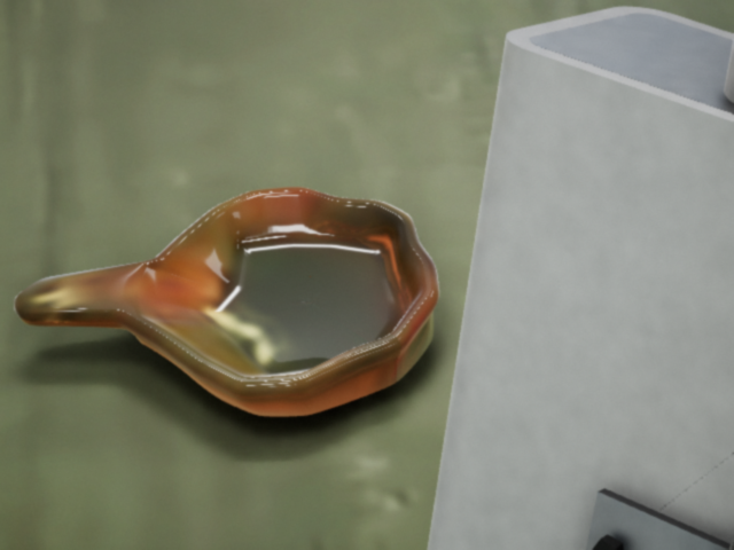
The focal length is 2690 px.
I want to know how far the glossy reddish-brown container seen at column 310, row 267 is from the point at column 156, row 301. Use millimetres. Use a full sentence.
The real-world distance between the glossy reddish-brown container seen at column 310, row 267 and the point at column 156, row 301 is approximately 41 millimeters.
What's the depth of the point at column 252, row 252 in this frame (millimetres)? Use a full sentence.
The distance from the camera to the point at column 252, row 252 is 686 millimeters.
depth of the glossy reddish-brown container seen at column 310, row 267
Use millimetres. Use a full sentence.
The glossy reddish-brown container seen at column 310, row 267 has a depth from the camera of 680 millimeters.
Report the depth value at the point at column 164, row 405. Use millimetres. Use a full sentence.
The distance between the lens and the point at column 164, row 405 is 662 millimeters.
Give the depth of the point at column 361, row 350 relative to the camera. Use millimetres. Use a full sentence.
The point at column 361, row 350 has a depth from the camera of 640 millimeters.
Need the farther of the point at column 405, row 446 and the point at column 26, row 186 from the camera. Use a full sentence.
Comparing the point at column 405, row 446 with the point at column 26, row 186, the object at greater depth is the point at column 26, row 186.
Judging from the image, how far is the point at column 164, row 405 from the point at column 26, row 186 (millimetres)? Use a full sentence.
The segment joining the point at column 164, row 405 and the point at column 26, row 186 has a length of 105 millimeters.
